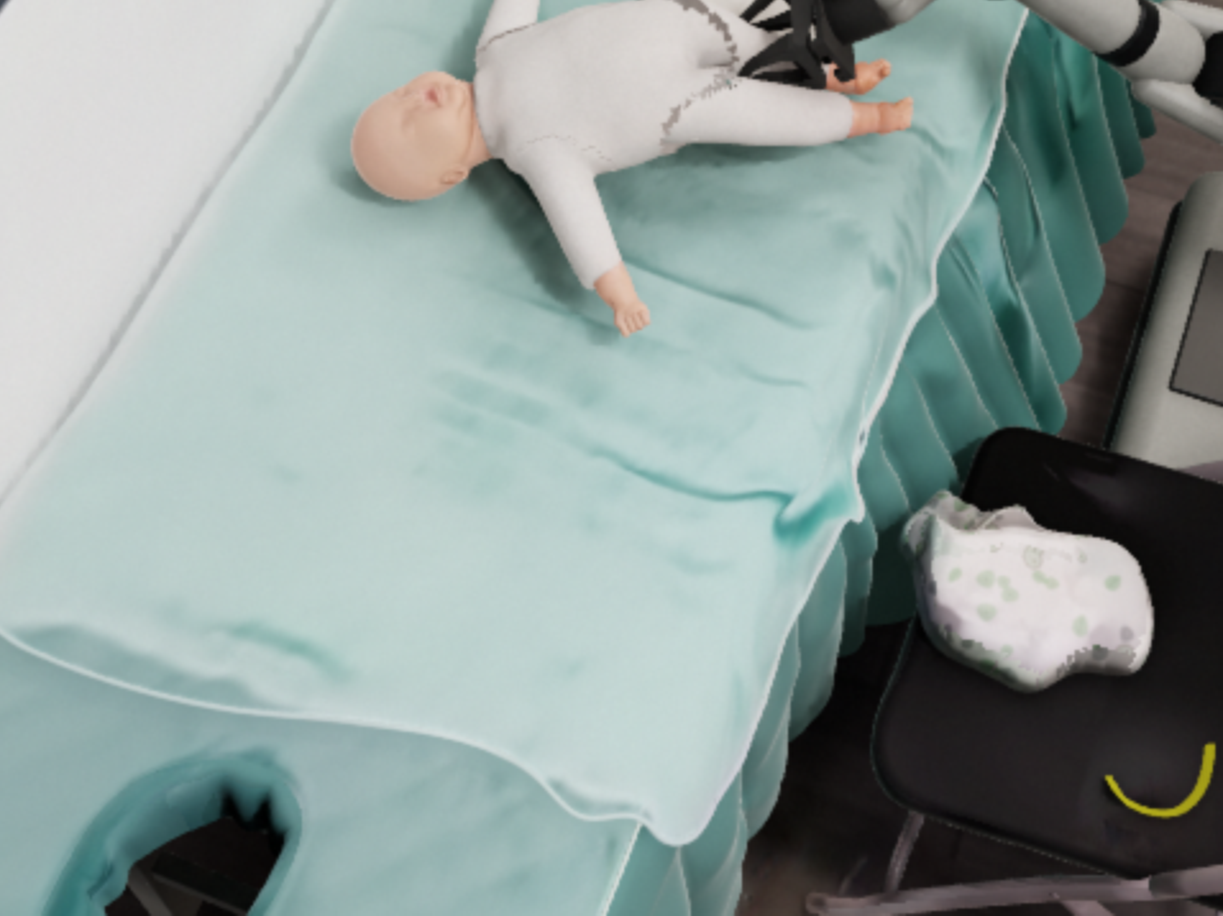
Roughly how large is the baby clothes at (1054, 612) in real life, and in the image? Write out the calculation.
Real span ≈ 23.4 cm
Edges: (903, 554), (1148, 648)
Apparent span = √((1148 - 903)² + (648 - 554)²) = 262 px
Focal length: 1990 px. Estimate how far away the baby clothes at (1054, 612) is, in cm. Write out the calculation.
Distance from the camera = focal length × real span / apparent span = 1990 × 23.4 / 262 = 177.7 cm
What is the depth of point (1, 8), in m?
1.446
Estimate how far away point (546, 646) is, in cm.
155.7
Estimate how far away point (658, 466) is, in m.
1.641
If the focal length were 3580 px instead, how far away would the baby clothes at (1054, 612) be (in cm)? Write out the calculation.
Distance from the camera = focal length × real span / apparent span = 3580 × 23.4 / 262 = 319.7 cm
